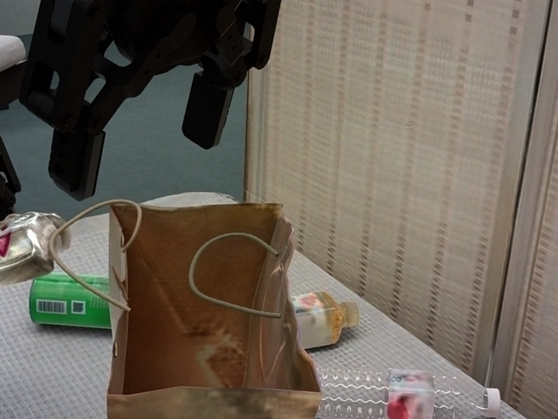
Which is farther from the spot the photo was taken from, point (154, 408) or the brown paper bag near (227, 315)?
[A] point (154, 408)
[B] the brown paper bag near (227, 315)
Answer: [B]
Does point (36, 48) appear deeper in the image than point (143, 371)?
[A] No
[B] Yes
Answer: [A]
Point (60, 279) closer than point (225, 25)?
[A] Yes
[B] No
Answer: [B]
